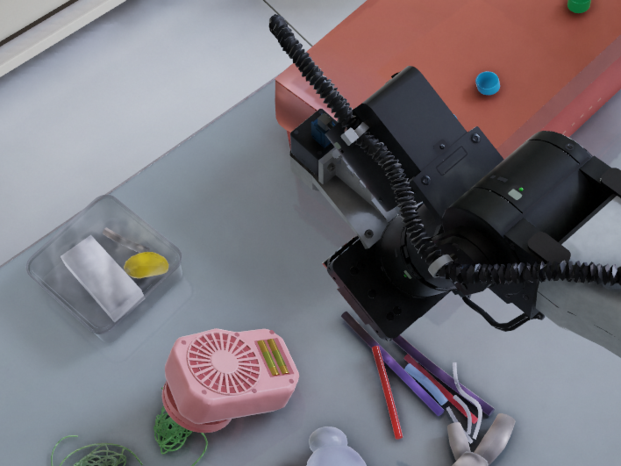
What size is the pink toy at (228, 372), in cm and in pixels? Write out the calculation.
True size ~ 12.2 cm
Edges: (162, 396), (289, 352)
Apparent size = sqrt((289 - 162)**2 + (396 - 352)**2) = 134 px
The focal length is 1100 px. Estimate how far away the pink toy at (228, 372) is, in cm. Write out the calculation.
Depth = focal length * true size / apparent size = 1100 * 12.2 / 134 = 100.1 cm
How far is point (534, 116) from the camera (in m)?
0.985
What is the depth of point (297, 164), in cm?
74.2
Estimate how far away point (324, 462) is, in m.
0.953
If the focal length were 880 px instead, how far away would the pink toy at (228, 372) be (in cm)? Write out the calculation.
Depth = focal length * true size / apparent size = 880 * 12.2 / 134 = 80.1 cm
